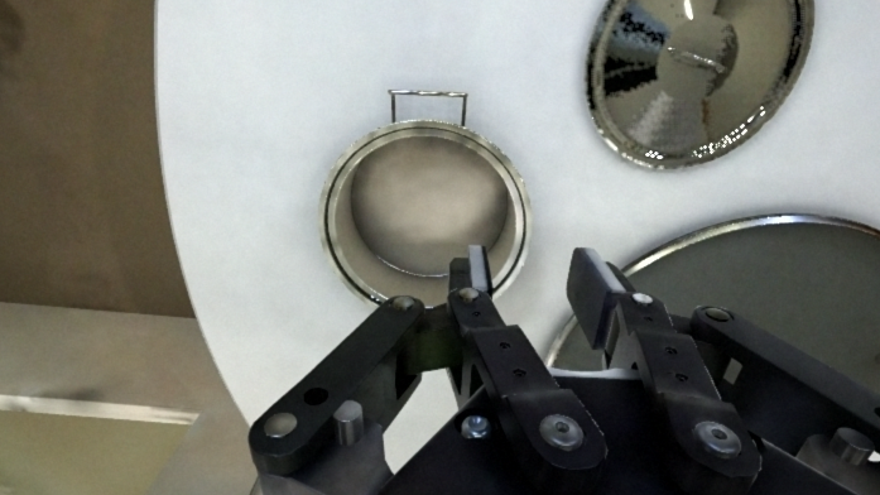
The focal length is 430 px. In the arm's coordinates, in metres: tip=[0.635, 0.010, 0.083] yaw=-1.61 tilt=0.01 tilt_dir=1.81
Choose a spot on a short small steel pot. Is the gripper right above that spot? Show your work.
Short small steel pot: pixel (445, 205)
Where the gripper would land: (505, 207)
Error right in the picture ≈ -0.032 m
Error up in the picture ≈ 0.000 m
Picture right, in the arm's axes = (cos(yaw), sin(yaw)) = (cos(-1.61), sin(-1.61)) = (-0.039, -0.999)
Picture up, in the arm's axes = (-sin(yaw), cos(yaw)) = (0.999, -0.039)
Move = error right · picture right + error up · picture up = -0.032 · (-0.039, -0.999) + 0.000 · (0.999, -0.039) = (0.001, 0.032) m
Goal = tip + move = (0.635, 0.010) + (0.001, 0.032) = (0.636, 0.042) m
Distance to move = √(0.001² + 0.032²) = 0.032 m
Lined up (within 0.02 m)? 0.032 ≥ 0.02, so no
